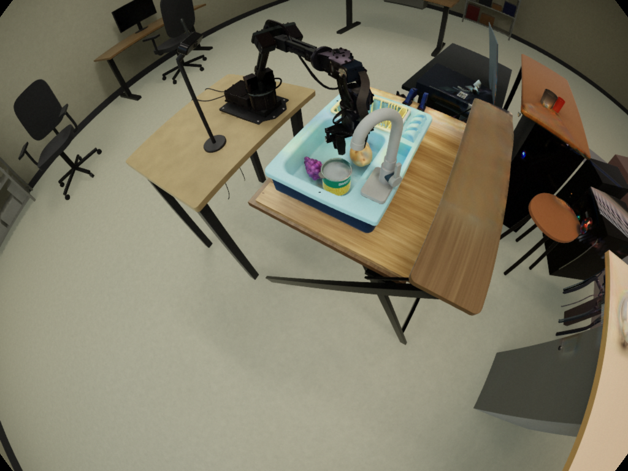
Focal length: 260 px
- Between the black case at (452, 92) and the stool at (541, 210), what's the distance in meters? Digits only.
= 0.654
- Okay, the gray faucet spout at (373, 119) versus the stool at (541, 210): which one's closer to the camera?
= gray faucet spout
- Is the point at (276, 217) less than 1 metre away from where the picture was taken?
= Yes.
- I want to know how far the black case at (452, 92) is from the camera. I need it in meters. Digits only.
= 0.869
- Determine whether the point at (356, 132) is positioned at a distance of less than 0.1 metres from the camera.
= No.
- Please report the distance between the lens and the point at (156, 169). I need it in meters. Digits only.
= 0.732
